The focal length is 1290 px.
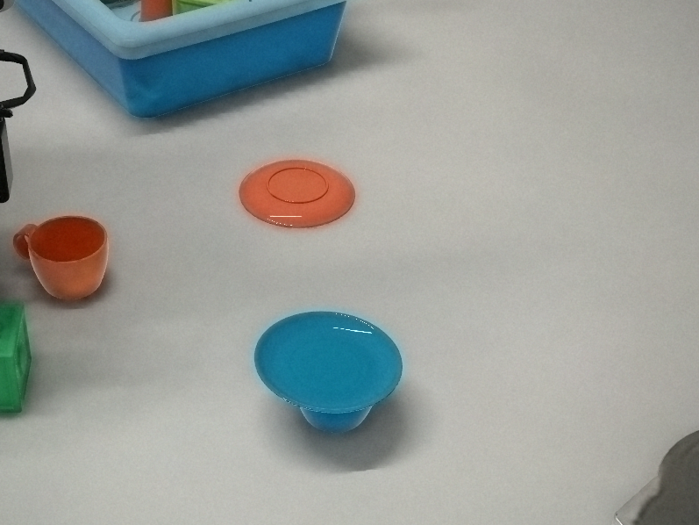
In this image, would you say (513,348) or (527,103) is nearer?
(513,348)

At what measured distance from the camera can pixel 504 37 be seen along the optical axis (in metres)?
1.318

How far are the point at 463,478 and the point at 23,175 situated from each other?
18.89 inches

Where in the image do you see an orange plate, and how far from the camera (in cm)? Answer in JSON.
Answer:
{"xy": [293, 192], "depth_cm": 107.2}

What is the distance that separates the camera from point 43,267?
0.939 metres

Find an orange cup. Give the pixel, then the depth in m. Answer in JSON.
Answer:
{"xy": [66, 256], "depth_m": 0.992}

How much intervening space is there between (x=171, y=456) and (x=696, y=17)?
2.673 feet

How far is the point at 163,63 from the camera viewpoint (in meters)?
1.127

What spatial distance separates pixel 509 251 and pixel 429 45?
33.8 cm

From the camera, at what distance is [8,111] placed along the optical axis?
775 millimetres

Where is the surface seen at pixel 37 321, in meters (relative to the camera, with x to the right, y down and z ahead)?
(-0.230, 0.044, 0.944)

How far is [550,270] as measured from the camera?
102.0cm

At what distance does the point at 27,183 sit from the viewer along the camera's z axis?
3.543 ft

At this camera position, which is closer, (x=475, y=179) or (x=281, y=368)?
(x=281, y=368)

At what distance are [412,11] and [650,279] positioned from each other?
1.531 ft

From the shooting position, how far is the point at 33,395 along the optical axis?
2.901 ft

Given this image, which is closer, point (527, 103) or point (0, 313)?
point (0, 313)

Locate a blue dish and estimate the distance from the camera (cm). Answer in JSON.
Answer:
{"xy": [357, 375], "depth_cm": 85.4}

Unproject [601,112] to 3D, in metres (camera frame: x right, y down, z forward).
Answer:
(0.236, -0.140, 1.211)

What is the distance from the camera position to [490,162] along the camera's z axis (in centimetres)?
113.6
